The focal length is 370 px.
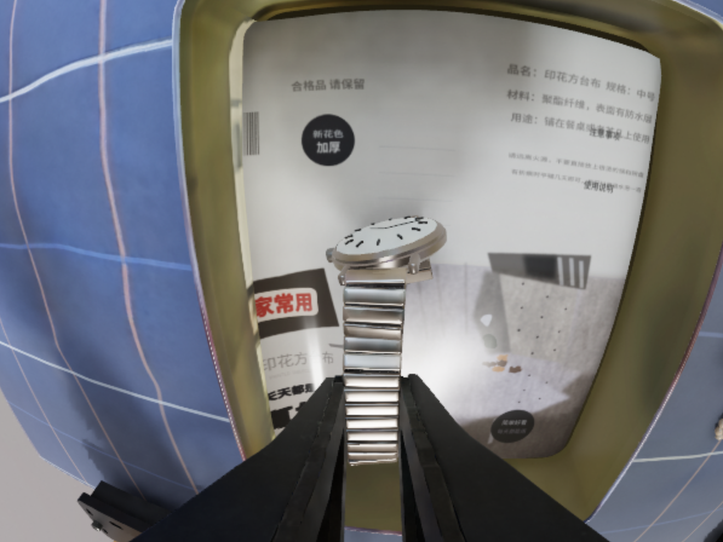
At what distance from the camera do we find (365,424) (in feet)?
0.293

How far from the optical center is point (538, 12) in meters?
0.092

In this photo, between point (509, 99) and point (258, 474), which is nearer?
point (258, 474)

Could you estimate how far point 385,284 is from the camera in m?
0.084

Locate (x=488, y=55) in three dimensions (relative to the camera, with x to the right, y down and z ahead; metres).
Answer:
(0.040, -0.070, 0.101)

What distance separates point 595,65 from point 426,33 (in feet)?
0.192

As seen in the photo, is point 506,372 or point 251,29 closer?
point 251,29

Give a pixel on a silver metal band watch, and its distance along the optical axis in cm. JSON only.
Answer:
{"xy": [379, 283], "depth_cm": 8.4}

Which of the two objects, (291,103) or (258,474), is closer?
(258,474)

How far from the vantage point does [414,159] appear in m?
0.121

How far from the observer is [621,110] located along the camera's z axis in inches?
3.97

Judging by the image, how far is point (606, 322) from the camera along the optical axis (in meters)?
0.133

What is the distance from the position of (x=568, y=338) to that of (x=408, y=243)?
3.78 inches

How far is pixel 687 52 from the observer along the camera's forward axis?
7.2 cm

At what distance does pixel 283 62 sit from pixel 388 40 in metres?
0.036

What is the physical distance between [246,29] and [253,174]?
0.173ft

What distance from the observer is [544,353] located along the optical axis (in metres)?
0.143

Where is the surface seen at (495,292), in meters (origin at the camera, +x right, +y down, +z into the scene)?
(0.051, 0.008, 0.136)
